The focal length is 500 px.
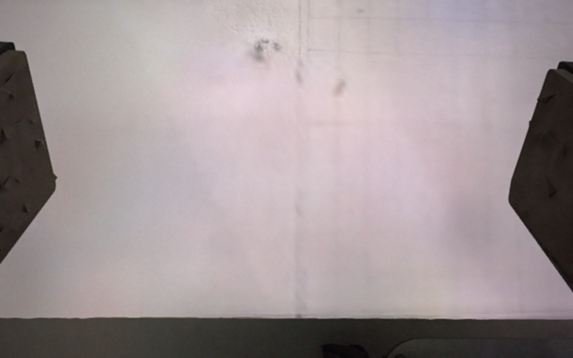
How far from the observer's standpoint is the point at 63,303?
30.5cm

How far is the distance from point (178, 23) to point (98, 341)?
31.47 inches

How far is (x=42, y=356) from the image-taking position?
3.079 ft

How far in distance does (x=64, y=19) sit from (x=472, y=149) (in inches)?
10.87

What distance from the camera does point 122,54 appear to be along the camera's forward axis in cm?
31.9

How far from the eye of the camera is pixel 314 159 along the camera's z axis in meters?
0.319

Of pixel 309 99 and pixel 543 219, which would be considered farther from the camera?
pixel 309 99

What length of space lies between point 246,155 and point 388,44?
0.118 metres

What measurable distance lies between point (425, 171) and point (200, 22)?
0.175 meters

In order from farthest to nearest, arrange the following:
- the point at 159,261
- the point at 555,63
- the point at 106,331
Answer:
1. the point at 106,331
2. the point at 555,63
3. the point at 159,261

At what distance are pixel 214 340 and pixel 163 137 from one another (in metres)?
0.725

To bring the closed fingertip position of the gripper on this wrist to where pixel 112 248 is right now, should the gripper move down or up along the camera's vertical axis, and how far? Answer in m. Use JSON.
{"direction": "down", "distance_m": 0.051}

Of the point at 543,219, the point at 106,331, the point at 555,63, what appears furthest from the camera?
the point at 106,331

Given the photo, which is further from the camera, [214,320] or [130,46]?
[214,320]

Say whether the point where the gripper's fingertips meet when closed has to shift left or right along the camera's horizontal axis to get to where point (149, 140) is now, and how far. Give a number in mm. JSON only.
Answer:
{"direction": "left", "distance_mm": 87}

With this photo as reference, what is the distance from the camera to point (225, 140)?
0.318 m

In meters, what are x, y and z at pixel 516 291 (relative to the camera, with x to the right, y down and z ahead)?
(0.147, 0.072, 0.319)

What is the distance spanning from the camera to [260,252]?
0.313m

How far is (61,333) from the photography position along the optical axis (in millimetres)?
943

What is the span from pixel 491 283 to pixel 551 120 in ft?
0.889

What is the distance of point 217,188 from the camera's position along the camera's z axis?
0.315 metres

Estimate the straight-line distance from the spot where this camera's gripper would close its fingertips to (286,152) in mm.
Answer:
237

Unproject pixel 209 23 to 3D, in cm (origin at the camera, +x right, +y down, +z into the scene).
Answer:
(-5.0, -10.1, 32.3)

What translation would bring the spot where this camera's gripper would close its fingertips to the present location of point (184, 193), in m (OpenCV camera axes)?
(-0.064, 0.017, 0.232)

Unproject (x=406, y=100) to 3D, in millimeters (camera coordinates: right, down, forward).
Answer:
(78, -51, 325)

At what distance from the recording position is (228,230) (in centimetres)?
31.3

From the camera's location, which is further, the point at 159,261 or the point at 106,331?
the point at 106,331
